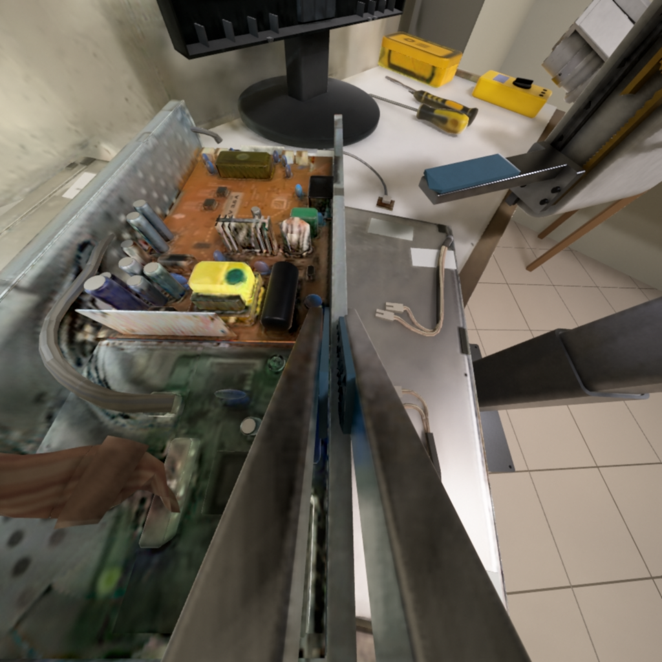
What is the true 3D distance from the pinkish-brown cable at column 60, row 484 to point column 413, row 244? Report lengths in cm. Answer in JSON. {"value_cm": 23.2}
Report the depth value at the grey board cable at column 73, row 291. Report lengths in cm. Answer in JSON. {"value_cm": 9.0}
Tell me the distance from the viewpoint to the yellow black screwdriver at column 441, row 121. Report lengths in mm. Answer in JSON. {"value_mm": 304}
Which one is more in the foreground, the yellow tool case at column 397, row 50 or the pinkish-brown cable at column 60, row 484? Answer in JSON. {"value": "pinkish-brown cable"}
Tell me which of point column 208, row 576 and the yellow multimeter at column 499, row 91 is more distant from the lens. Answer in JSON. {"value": "yellow multimeter at column 499, row 91"}
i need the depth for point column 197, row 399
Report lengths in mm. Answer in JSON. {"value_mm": 95}
